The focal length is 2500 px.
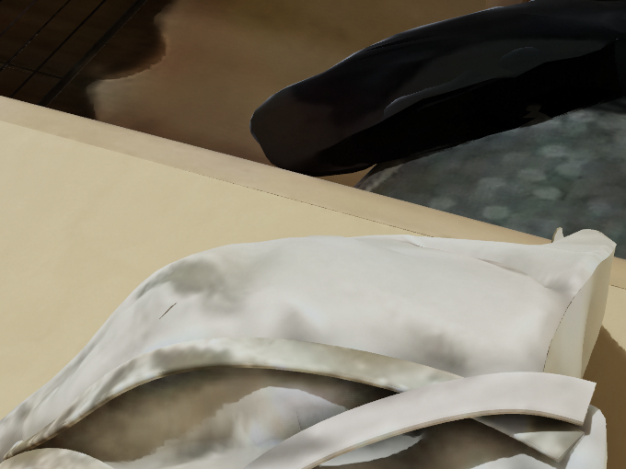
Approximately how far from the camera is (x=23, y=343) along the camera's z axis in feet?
2.818

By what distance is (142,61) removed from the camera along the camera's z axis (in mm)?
2378

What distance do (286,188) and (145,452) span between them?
268mm

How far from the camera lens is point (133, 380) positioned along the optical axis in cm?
65.8

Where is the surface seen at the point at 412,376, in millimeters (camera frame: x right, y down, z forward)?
(26, 37, 648)

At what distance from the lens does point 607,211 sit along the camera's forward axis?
1396 mm

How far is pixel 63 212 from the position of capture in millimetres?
917

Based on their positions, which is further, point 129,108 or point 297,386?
point 129,108

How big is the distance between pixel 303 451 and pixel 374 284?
0.190ft

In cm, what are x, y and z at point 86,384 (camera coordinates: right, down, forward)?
(-6.2, 4.1, 68.1)

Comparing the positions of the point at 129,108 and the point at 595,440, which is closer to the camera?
the point at 595,440

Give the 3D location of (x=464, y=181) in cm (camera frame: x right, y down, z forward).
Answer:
(8.6, -3.0, 142.1)

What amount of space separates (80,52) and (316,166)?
3.347ft

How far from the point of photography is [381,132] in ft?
4.723

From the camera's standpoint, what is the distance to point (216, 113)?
230.7 cm

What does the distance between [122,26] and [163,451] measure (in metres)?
1.786

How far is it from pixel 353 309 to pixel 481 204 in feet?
2.448

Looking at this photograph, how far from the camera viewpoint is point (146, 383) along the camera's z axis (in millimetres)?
667

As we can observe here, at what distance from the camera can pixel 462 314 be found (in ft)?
2.202

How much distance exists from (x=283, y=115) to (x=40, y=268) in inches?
21.65
